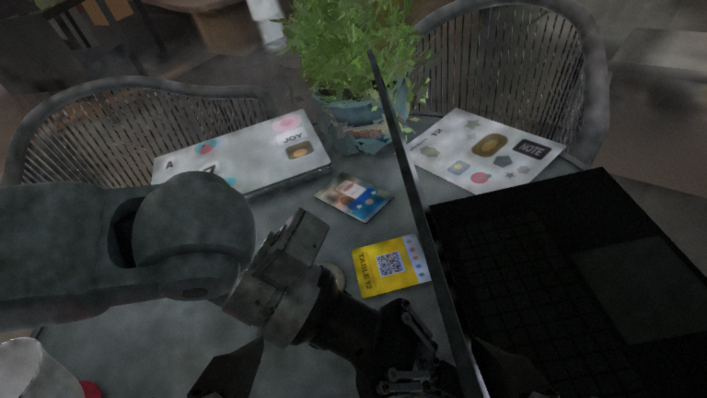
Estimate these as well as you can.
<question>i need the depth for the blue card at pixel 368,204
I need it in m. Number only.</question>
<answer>0.600</answer>
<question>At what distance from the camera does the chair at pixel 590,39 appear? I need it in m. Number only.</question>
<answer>0.854</answer>
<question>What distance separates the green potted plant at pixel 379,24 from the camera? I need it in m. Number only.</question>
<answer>0.591</answer>
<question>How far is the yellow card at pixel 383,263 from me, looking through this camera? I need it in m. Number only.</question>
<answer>0.514</answer>
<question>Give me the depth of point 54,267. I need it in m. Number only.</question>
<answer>0.270</answer>
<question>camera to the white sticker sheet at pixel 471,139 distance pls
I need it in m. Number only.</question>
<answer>0.669</answer>
